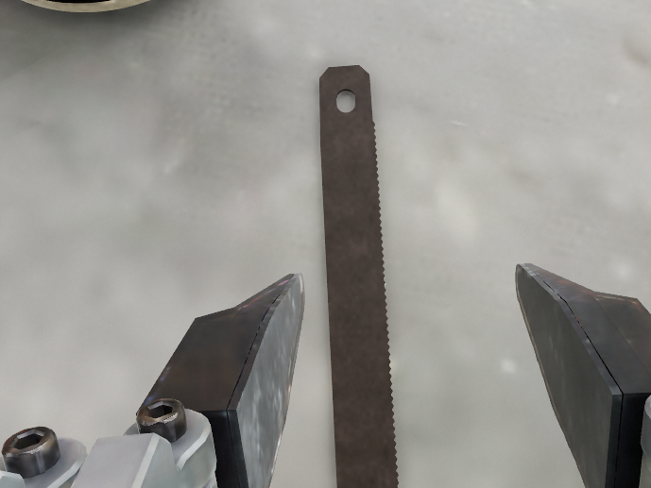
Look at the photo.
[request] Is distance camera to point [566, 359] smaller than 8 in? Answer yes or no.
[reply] yes
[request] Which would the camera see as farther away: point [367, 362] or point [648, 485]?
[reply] point [367, 362]
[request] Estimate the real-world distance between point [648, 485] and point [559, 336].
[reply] 1.2 in
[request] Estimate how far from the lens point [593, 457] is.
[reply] 3.2 in
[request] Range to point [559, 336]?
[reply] 3.8 in
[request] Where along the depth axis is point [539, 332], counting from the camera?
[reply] 4.4 in
